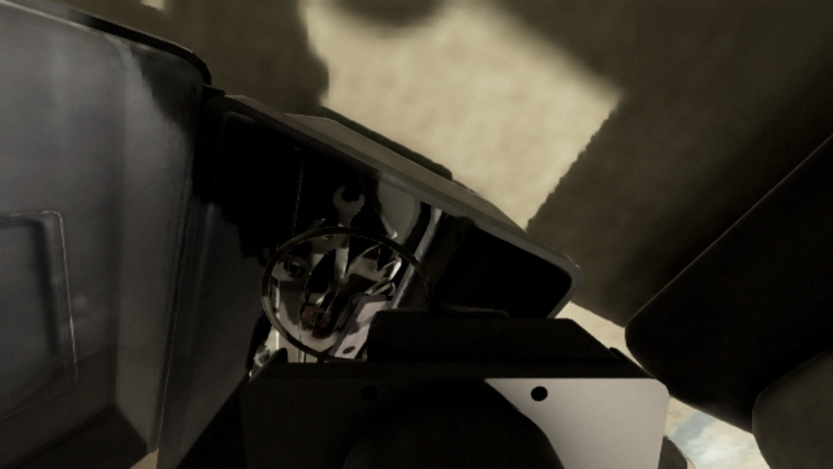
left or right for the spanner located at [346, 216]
The lateral correction needed for the spanner located at [346, 216] is to the left.

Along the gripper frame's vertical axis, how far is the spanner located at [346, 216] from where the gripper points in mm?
Relative to where the jaws point in the wrist view, the spanner located at [346, 216] is 56 mm up.

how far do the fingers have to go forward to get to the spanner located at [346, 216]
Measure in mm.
Projected onto the approach axis, the distance from the fingertips to the spanner located at [346, 216] comes to 52 mm.

